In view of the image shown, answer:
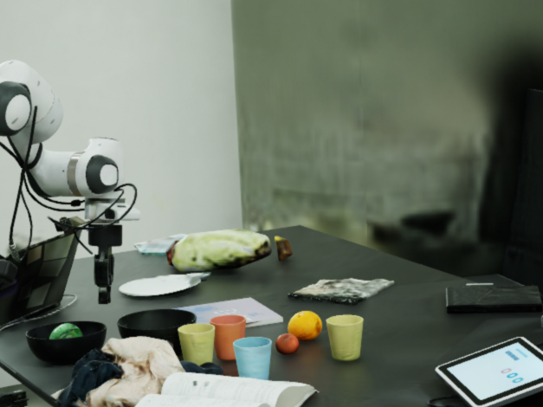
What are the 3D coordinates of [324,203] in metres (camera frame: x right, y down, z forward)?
(0.171, -0.001, 5.010)

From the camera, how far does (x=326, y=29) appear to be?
488.4 cm

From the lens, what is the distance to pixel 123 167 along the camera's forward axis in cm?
335.6

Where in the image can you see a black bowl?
(163, 326)

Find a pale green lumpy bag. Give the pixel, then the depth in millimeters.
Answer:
(211,245), 4026 millimeters

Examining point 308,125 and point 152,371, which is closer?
point 152,371

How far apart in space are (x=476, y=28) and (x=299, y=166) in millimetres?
734

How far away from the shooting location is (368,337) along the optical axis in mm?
3383

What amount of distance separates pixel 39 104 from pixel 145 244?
1411 mm

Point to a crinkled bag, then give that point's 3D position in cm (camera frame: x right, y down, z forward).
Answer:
(339,293), at (16.5, 21.9, 372.8)

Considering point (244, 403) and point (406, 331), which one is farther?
point (406, 331)

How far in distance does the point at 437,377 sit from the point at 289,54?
2102 mm

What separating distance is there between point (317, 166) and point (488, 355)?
6.710ft

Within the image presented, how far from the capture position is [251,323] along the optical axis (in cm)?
351.0

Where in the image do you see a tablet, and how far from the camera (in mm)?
[479,375], 2932 mm

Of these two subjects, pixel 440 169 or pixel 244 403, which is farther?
pixel 440 169

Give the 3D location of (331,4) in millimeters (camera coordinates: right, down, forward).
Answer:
(188, -626, 4861)

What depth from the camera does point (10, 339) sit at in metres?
3.508

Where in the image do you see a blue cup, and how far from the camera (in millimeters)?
(258, 359), 3057 millimeters

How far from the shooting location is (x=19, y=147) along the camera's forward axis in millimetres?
3177

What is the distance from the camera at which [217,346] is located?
3.252m

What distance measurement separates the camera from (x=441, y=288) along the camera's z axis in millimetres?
3771
